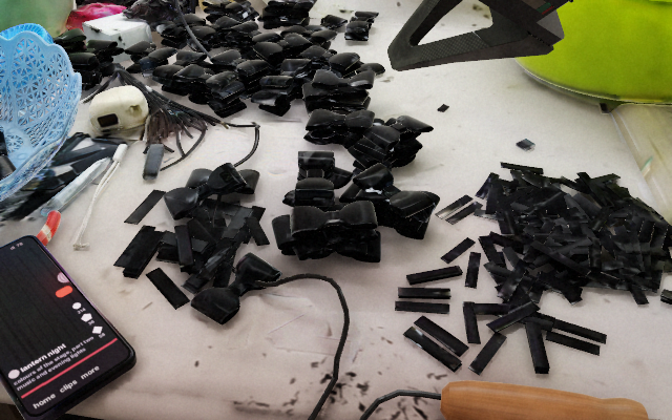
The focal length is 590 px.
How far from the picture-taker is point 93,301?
43.5 cm

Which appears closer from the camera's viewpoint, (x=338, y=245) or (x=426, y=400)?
(x=426, y=400)

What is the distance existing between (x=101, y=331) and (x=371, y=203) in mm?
216

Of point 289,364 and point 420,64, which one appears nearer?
point 420,64

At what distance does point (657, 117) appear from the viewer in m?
0.59

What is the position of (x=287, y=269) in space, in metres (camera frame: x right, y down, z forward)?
(-0.038, 0.046, 0.460)

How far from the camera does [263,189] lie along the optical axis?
1.777 feet

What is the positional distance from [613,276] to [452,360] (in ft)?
0.52

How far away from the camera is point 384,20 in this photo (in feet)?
2.81

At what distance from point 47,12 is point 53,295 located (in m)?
0.51

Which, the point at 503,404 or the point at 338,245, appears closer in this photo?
the point at 503,404

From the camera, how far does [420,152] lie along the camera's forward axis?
1.930 ft

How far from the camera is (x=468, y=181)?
1.805 feet

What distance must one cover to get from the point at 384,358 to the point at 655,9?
41.8 cm

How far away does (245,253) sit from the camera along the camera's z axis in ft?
1.56

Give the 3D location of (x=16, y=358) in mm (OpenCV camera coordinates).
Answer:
(-204, 95, 379)

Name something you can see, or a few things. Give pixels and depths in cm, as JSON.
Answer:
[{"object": "black bow", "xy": [294, 40], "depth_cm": 70.9}, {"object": "black strip", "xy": [500, 339], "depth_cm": 40.3}]

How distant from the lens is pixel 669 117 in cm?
59.4
